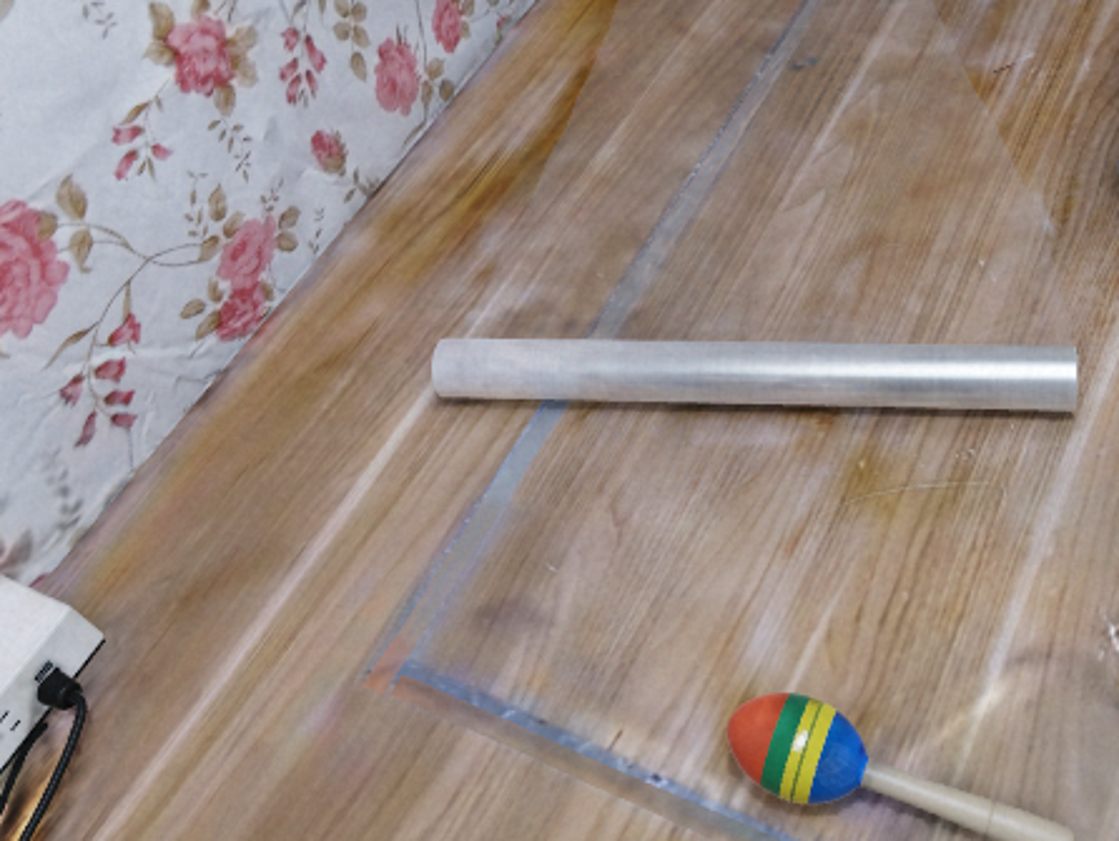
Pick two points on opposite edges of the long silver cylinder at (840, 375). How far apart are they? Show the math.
Actual size ≈ 44.6 cm
Edges: (431, 370), (1078, 379)
Apparent size = √((1078 - 431)² + (379 - 370)²) = 647 px
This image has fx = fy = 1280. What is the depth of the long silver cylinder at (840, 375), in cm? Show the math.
Distance from the camera = focal length · actual size / apparent size = 1280 · 44.6 / 647 = 88.2 cm
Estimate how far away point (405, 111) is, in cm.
111.8
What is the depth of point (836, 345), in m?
0.874
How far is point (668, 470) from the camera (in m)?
0.878
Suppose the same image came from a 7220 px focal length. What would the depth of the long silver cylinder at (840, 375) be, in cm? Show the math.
Distance from the camera = focal length · actual size / apparent size = 7220 · 44.6 / 647 = 497.7 cm
